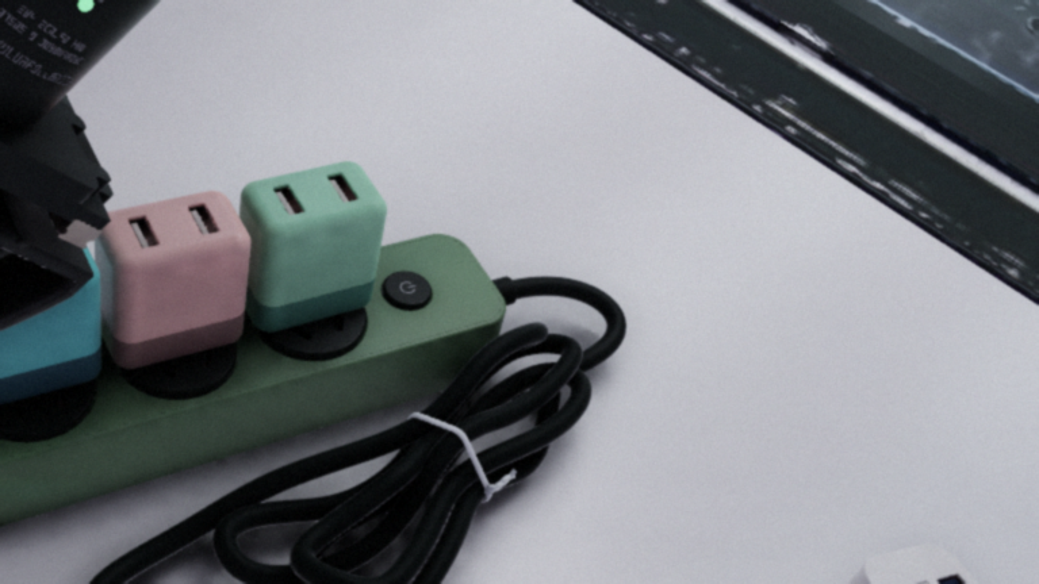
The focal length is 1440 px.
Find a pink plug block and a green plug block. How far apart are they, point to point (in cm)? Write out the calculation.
Pink plug block: pixel (160, 291), depth ≈ 41.3 cm
Green plug block: pixel (290, 254), depth ≈ 43.0 cm
Offset in the image plane ≈ 3.6 cm
Depth offset = 43.0 - 41.3 = 1.7 cm
Straight-line distance = sqrt(offset in the image plane^2 + depth offset^2) = sqrt(3.6^2 + 1.7^2) = 4.0 cm
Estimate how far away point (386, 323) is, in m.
0.471
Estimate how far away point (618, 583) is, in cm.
45.5
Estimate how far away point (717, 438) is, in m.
0.506
